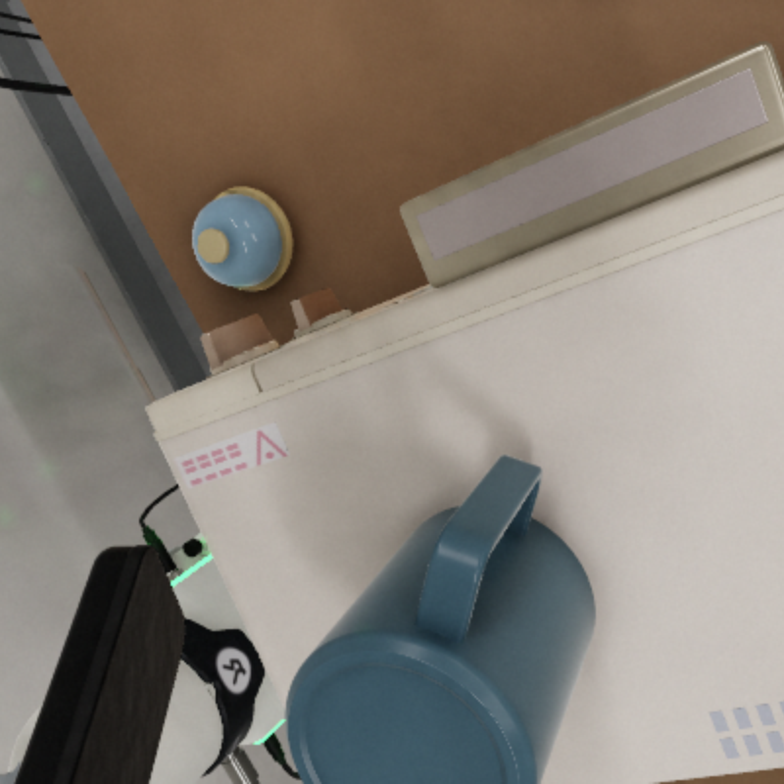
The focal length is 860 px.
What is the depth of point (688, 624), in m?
0.311
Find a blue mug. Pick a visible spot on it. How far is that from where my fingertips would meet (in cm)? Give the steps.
Where the fingertips would meet: at (486, 507), depth ≈ 12.3 cm
Blue mug: at (512, 639), depth ≈ 25.4 cm
Ahead = object depth - fingertip depth = 25.4 - 12.3 = 13.1 cm
Right of the fingertips ≈ 1.2 cm
Down from the fingertips ≈ 5.7 cm
Straight-line distance = sqrt(ahead^2 + right^2 + down^2) = sqrt(13.1^2 + 1.2^2 + 5.7^2) = 14.3 cm
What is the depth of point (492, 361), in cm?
30.7
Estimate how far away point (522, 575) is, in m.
0.283
